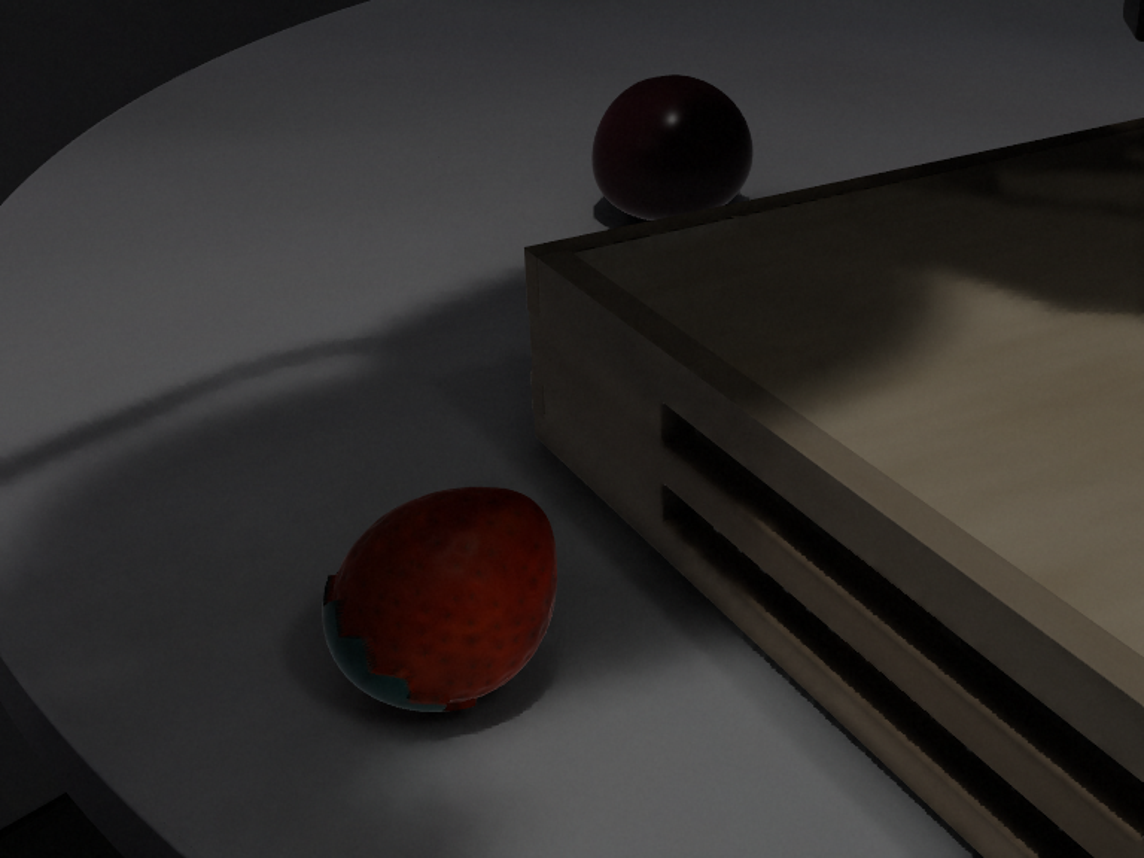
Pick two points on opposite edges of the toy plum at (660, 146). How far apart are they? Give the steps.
Real span ≈ 5.4 cm
Edge pixels: (591, 161), (749, 129)
Apparent span = sqrt((749 - 591)^2 + (161 - 129)^2) = 161 px
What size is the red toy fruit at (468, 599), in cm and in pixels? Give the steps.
Real span ≈ 4.6 cm
Edge pixels: (323, 599), (555, 599)
Apparent span = 555 - 323 = 232 px
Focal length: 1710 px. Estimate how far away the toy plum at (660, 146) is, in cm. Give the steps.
Depth = focal length * real span / apparent span = 1710 * 5.4 / 161 = 57.4 cm
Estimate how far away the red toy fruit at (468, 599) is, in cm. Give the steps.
Depth = focal length * real span / apparent span = 1710 * 4.6 / 232 = 33.9 cm
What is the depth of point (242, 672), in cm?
36.1
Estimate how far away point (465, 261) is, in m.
0.56
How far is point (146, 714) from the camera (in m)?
0.35
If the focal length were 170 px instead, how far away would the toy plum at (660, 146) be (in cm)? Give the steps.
Depth = focal length * real span / apparent span = 170 * 5.4 / 161 = 5.7 cm
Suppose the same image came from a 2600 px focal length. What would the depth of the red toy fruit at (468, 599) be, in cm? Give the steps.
Depth = focal length * real span / apparent span = 2600 * 4.6 / 232 = 51.6 cm
